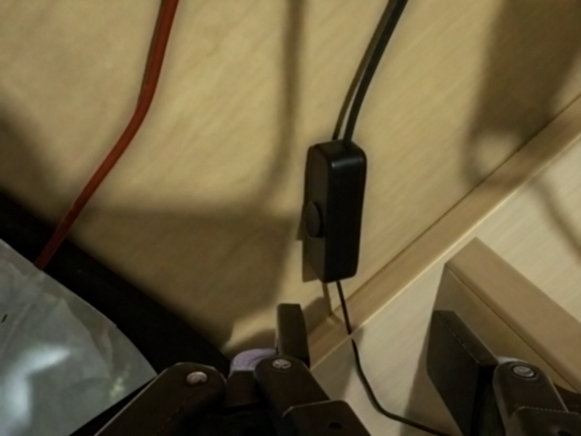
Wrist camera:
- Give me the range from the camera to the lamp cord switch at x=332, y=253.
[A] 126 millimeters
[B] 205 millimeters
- B
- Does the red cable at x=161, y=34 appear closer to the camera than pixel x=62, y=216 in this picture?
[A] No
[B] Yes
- B
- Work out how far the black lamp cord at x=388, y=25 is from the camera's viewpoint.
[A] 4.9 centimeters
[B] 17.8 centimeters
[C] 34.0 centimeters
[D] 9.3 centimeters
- B
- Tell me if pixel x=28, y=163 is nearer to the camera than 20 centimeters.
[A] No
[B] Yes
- B
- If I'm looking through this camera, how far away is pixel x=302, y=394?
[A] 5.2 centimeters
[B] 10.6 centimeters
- B
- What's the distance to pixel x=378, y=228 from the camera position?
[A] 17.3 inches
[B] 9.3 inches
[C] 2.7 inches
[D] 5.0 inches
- B
